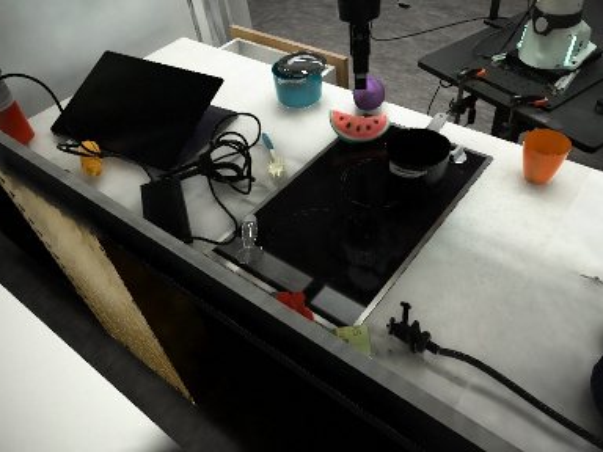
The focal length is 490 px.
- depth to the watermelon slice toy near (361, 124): 0.976 meters
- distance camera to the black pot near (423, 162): 0.933 meters
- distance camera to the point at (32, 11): 1.191 meters
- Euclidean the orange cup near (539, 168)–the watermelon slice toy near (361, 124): 0.343 meters
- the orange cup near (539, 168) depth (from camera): 0.833 meters
